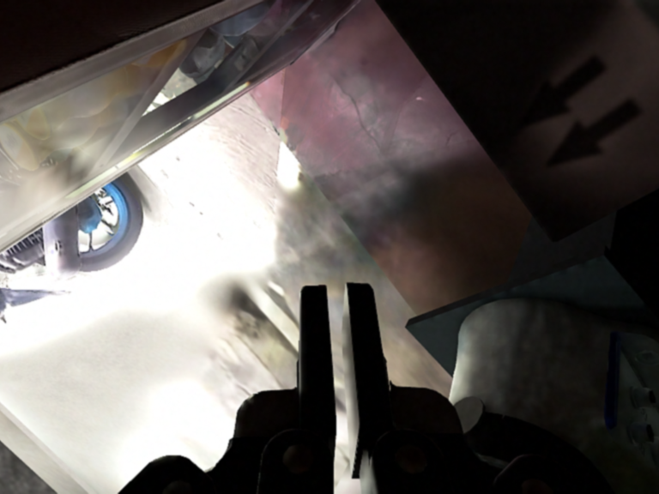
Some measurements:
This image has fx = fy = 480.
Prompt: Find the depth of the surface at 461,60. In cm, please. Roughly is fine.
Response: 28 cm from the camera.

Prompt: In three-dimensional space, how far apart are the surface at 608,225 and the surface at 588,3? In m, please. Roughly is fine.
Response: Close to 0.32 m.

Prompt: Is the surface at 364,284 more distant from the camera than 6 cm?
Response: Yes.

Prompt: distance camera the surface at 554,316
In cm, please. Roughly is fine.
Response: Roughly 38 cm from the viewpoint.

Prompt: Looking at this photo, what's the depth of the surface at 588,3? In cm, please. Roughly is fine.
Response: The surface at 588,3 sits about 23 cm away.

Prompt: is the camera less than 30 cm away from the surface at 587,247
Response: No.

